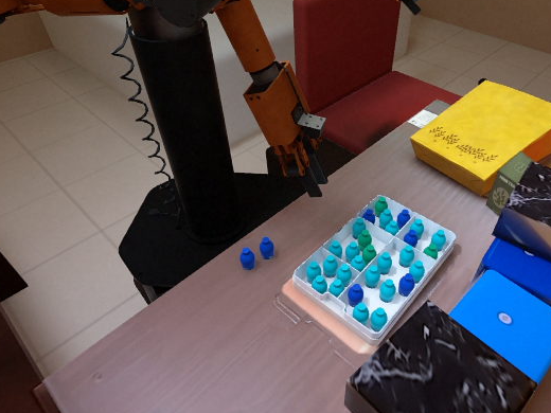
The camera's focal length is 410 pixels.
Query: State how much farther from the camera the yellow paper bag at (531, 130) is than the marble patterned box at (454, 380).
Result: 418 mm.
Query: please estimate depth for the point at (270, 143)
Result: 564 mm.
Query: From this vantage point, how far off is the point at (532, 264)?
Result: 533 mm.
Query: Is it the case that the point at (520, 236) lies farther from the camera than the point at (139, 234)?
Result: No.
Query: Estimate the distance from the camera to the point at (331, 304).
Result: 630 mm.
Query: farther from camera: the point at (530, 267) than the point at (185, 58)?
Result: No.
